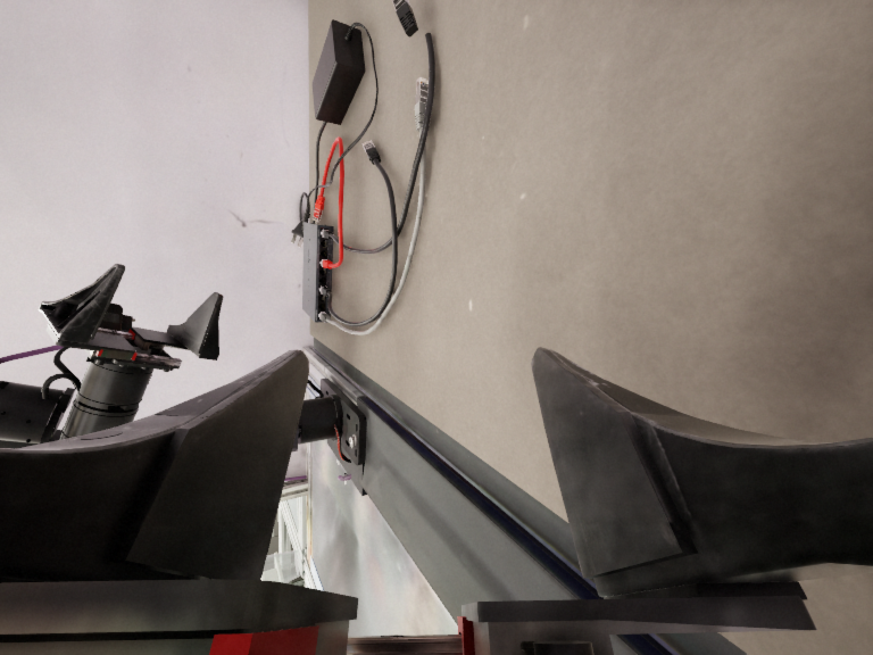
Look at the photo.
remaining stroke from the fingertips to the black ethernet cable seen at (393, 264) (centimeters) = 20.9
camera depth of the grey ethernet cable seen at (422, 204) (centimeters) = 35.4
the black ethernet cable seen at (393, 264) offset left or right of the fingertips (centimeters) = 3.6 left
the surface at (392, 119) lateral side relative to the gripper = left
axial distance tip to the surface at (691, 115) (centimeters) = 8.5
